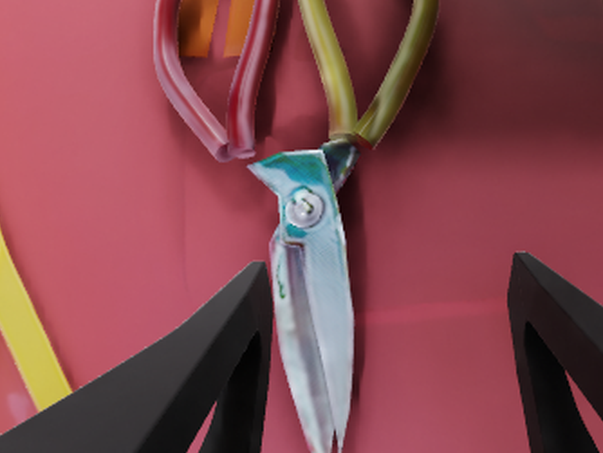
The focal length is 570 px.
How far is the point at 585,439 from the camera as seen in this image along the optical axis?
0.300 ft

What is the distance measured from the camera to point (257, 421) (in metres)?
0.11

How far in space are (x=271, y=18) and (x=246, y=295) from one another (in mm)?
126

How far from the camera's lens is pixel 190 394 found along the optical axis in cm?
7.3

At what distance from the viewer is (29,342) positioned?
0.653 feet

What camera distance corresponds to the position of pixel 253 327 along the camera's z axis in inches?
4.12

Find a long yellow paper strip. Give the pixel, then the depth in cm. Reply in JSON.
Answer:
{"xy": [4, 278], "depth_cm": 20.5}

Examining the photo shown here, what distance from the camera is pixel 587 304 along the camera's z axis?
0.08 metres

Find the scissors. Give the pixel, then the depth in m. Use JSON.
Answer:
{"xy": [320, 320], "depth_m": 0.176}

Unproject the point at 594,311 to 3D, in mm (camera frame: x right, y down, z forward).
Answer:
(44, 14, 79)

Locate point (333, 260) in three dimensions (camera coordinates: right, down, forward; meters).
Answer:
(0.010, 0.011, 0.177)

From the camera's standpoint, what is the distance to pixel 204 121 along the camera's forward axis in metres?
0.19

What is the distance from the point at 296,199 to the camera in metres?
0.18
